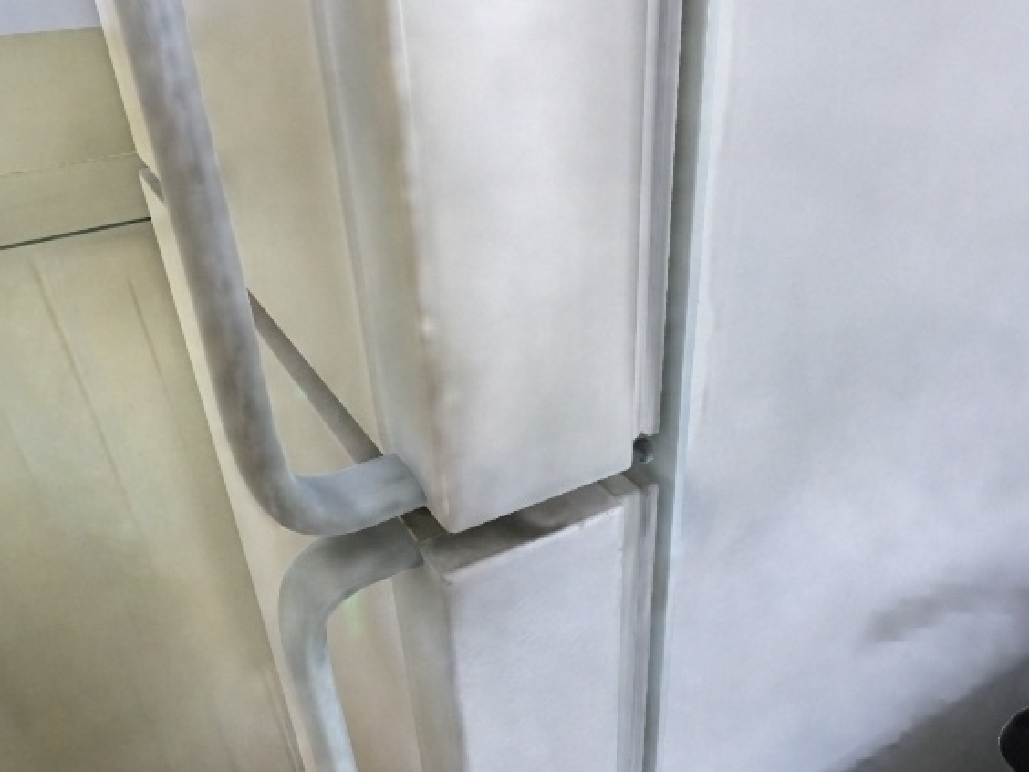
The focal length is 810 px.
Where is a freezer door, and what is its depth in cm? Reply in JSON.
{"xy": [513, 130], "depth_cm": 19.8}
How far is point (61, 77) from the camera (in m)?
0.77
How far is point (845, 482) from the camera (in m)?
0.34
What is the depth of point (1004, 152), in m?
0.29
